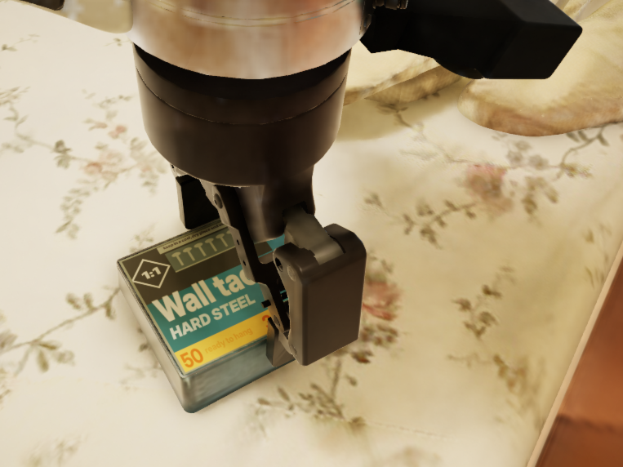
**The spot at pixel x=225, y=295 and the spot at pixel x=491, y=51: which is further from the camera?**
the spot at pixel x=225, y=295

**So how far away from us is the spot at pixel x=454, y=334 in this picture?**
0.401 meters

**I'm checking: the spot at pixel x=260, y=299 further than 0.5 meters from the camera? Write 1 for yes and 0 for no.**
0

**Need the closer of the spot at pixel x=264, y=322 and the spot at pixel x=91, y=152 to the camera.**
the spot at pixel x=264, y=322

